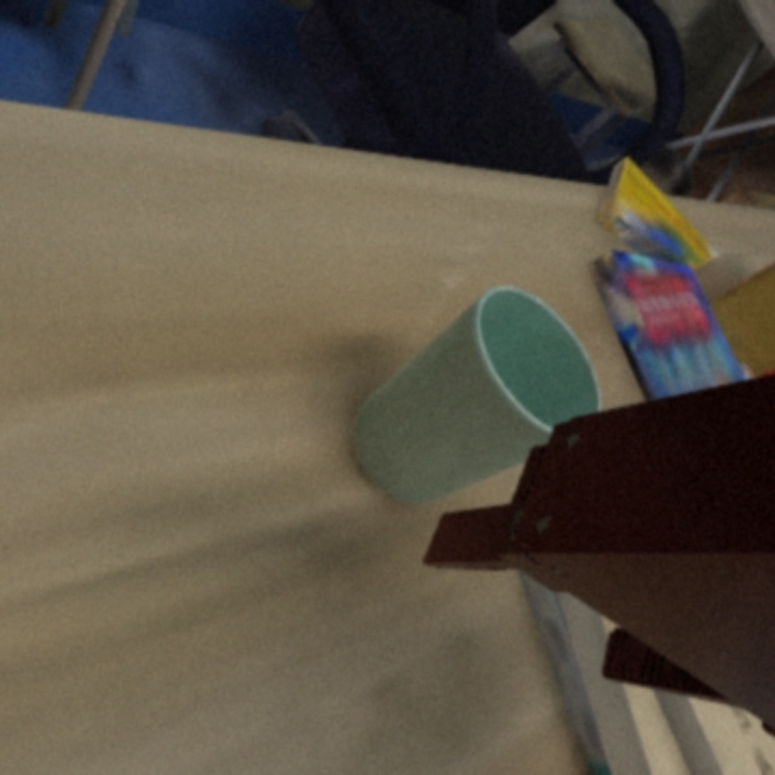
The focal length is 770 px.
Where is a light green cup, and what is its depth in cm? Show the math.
Position in the image: (522, 384)
Edge pixels: (366, 472), (571, 331)
Apparent span = sqrt((571 - 366)^2 + (472 - 331)^2) = 249 px
Actual span ≈ 12.2 cm
Depth = focal length * actual span / apparent span = 770 * 12.2 / 249 = 37.7 cm
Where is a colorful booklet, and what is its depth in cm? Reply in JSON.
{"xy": [689, 356], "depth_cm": 63.3}
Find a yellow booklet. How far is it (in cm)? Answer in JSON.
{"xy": [627, 192], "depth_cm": 75.0}
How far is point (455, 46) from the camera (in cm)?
133.6
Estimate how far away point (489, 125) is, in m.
1.26
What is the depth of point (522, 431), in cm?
32.6
